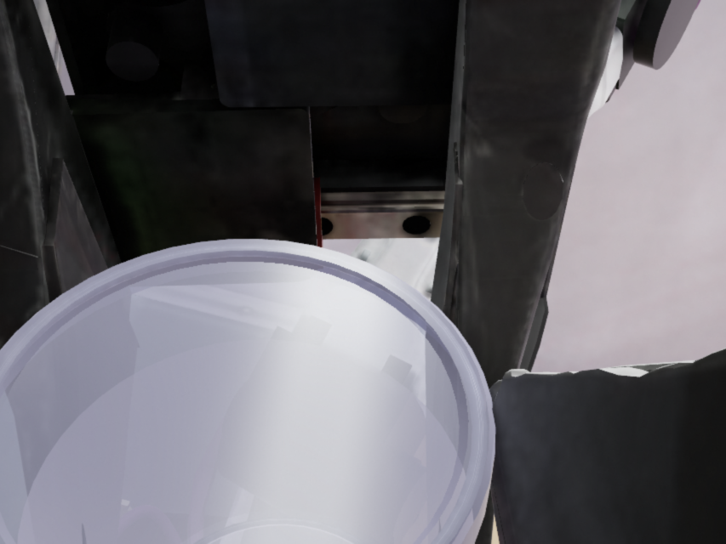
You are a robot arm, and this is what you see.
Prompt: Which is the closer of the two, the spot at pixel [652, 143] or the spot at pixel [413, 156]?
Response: The spot at pixel [413, 156]

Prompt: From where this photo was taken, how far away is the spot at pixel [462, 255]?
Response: 154 mm

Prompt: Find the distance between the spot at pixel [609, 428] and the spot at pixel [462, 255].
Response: 77 mm

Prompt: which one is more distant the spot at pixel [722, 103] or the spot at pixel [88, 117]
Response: The spot at pixel [722, 103]

